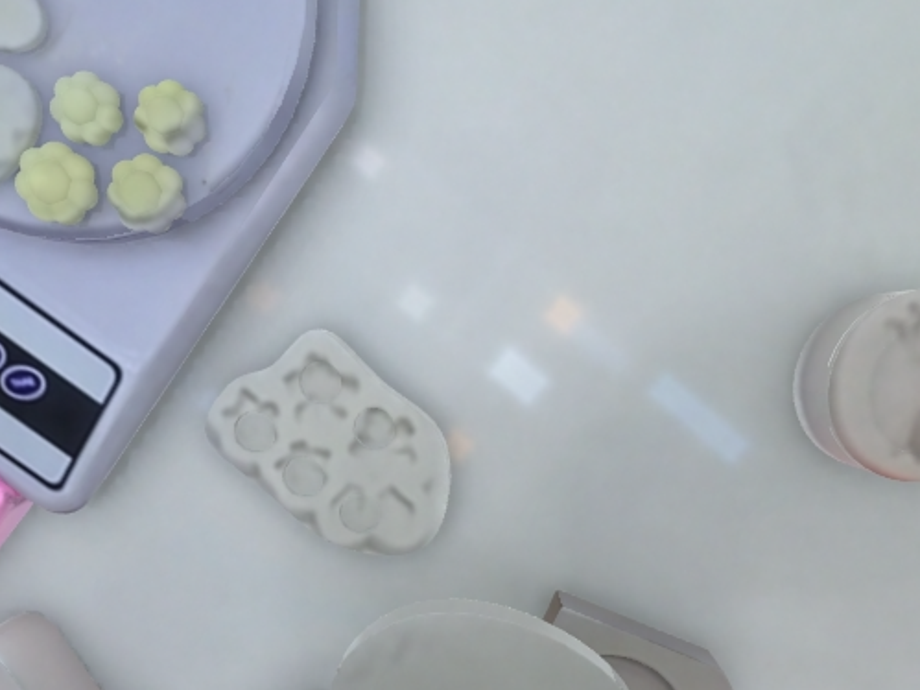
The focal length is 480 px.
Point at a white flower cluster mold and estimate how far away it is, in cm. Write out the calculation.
Pixel: (340, 432)
Edges: (252, 372), (436, 533)
Size in pixels = √((436 − 252)² + (533 − 372)²) = 244 px
True size ≈ 8.8 cm
Distance from the camera = focal length × true size ÷ size in pixels = 480 × 8.8 ÷ 244 = 17.3 cm
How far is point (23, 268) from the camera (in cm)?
15.3
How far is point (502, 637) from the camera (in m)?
0.122
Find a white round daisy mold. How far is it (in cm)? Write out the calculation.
Pixel: (869, 399)
Edges: (908, 290), (908, 481)
Size in pixels = 481 − 290 = 191 px
True size ≈ 6.4 cm
Distance from the camera = focal length × true size ÷ size in pixels = 480 × 6.4 ÷ 191 = 16.1 cm
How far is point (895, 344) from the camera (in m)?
0.161
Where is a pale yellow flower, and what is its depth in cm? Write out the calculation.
Pixel: (177, 107)
Edges: (145, 140), (193, 93)
Size in pixels = √((193 − 145)² + (140 − 93)²) = 67 px
True size ≈ 1.8 cm
Distance from the camera = focal length × true size ÷ size in pixels = 480 × 1.8 ÷ 67 = 12.9 cm
